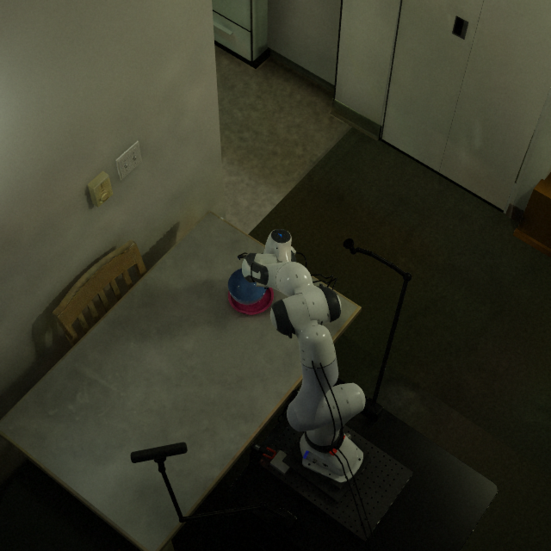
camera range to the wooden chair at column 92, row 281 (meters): 3.46
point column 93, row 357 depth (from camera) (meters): 3.42
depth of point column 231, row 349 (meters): 3.45
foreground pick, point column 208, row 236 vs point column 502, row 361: point column 208, row 236
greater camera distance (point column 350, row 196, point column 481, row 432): point column 350, row 196
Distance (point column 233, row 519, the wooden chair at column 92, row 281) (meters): 1.20
